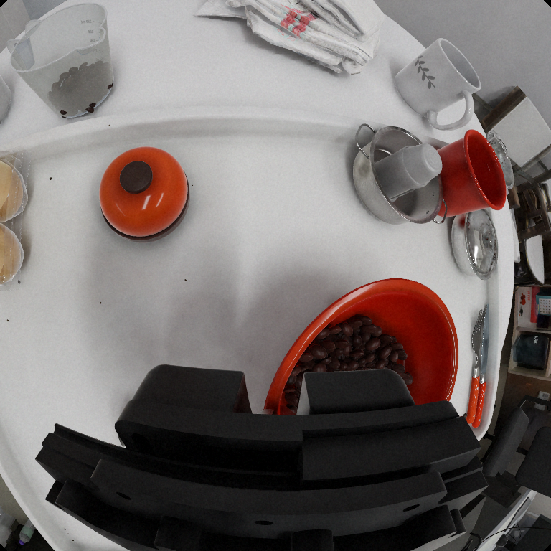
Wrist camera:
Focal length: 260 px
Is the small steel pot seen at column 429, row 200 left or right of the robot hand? right
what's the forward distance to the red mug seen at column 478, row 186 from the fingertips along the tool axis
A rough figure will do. about 10 cm
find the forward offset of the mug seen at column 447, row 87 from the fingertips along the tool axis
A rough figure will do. about 18 cm
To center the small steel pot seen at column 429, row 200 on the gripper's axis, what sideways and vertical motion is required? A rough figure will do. right: 16 cm / up: 12 cm
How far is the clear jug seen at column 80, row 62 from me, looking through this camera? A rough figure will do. about 11 cm
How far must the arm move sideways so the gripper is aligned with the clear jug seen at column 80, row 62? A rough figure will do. left: 14 cm
